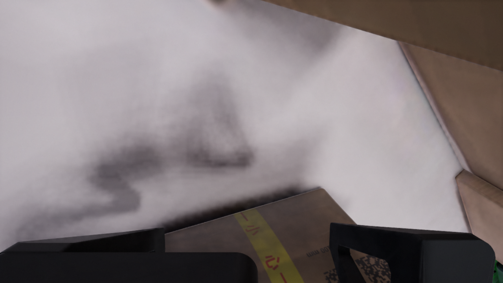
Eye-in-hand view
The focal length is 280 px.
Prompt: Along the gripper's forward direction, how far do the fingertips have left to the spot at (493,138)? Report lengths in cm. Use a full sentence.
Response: The approach-axis offset between the TCP and the spot at (493,138) is 7.2 cm.

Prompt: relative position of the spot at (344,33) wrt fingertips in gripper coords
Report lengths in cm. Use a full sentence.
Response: The TCP reaches the spot at (344,33) after a tool-frame translation of 5.9 cm to the right, 11.4 cm up and 3.5 cm forward.

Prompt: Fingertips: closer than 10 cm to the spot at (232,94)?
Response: yes

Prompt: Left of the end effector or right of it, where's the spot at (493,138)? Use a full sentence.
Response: The side of the gripper that the spot at (493,138) is on is the right.

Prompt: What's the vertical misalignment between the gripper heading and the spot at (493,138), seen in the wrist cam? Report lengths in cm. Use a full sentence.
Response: According to the wrist camera, the spot at (493,138) sits relative to the claw's center line at 4.4 cm up.

